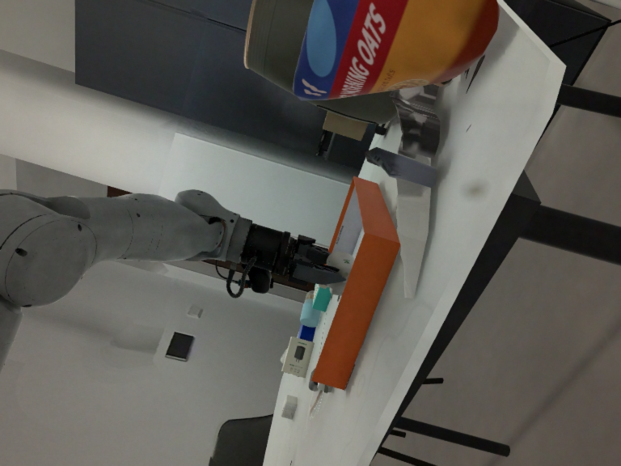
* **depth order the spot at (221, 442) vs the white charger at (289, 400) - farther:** The spot at (221, 442).
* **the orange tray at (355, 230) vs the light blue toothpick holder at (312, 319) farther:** The light blue toothpick holder.
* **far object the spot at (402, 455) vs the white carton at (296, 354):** The spot at (402, 455).
